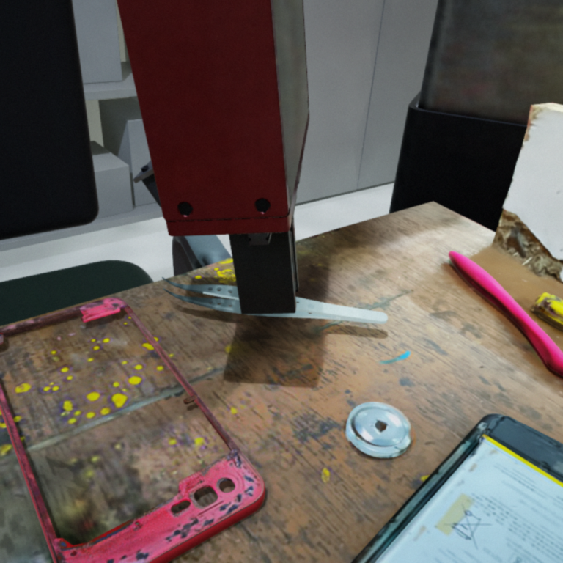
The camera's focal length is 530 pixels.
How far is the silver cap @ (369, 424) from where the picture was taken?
23.7 cm

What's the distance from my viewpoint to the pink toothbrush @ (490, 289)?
32.8 cm

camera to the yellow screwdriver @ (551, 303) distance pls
31.8 cm

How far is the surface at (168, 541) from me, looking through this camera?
18.2 cm

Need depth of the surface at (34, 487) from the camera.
19.6 cm

